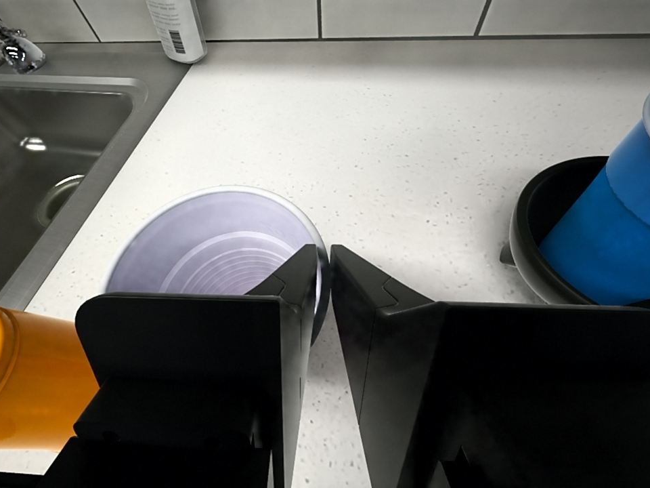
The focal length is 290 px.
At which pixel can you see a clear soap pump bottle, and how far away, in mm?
[188, 47], 393 mm

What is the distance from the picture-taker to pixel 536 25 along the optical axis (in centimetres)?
39.0

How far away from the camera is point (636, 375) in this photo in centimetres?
4.2

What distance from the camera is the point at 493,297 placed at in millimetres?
243

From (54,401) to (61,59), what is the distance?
60.6 cm

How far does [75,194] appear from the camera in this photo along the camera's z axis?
30.7 cm

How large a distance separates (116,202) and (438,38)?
45.7 cm

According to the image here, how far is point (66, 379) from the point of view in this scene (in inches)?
5.23

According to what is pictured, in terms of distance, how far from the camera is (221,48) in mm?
440

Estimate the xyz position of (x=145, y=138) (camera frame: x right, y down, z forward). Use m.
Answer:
(-0.233, -0.136, 0.346)

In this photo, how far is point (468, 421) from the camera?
0.04m

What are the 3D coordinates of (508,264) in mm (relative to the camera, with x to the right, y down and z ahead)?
(135, 15, 244)

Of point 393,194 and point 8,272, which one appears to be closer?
point 393,194

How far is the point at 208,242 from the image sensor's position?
0.15 metres

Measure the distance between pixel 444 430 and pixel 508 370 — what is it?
0.01 meters

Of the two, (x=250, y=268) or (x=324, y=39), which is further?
(x=324, y=39)

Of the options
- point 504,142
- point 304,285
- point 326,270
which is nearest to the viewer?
point 304,285

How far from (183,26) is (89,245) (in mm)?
316
